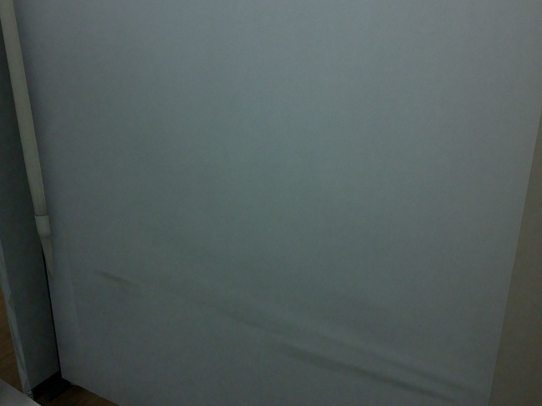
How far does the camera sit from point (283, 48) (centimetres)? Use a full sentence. Along the camera's viewing axis, point (283, 48) is 174 cm out.
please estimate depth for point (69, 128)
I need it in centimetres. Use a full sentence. Point (69, 128) lies at roughly 226 cm from the camera.
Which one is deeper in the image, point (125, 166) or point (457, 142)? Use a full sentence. In this photo, of point (457, 142) and point (125, 166), the more distant one is point (125, 166).
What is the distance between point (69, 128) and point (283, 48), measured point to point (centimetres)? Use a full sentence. The estimated distance from point (283, 48) to point (69, 128) is 85 cm.
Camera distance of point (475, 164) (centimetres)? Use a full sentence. The camera sees point (475, 164) at a depth of 161 cm.
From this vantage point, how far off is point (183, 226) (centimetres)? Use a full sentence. Point (183, 226) appears at a camera distance of 217 cm.
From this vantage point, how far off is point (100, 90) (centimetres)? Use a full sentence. The distance from the camera to point (100, 90) is 212 cm.
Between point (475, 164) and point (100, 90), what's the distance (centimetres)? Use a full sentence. Point (475, 164) and point (100, 90) are 111 cm apart.
